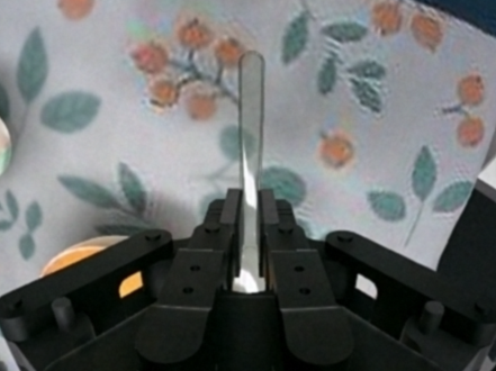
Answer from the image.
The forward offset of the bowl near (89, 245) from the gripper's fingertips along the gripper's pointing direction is 2.4 centimeters.
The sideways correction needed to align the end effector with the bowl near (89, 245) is 8.9 centimeters to the left.
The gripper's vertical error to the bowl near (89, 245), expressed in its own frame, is 3.1 centimeters down.
